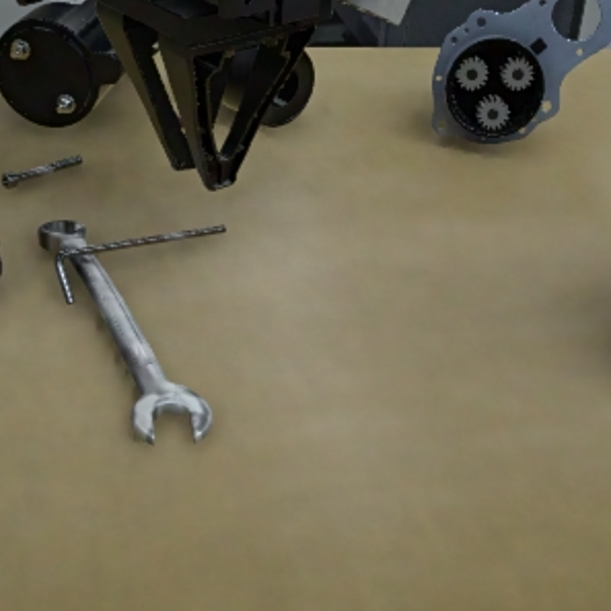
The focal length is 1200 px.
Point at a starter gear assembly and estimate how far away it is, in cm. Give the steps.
Location: (494, 73)
Opposite edges: (482, 10), (559, 102)
Size in pixels = sqrt((559 - 482)^2 + (102 - 10)^2) = 120 px
Actual size: about 7.0 cm
Depth = focal length * actual size / size in pixels = 1200 * 7.0 / 120 = 70.0 cm
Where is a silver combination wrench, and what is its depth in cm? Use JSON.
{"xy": [140, 356], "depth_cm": 49.0}
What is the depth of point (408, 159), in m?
0.69
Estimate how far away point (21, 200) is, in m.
0.62
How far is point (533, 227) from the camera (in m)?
0.63
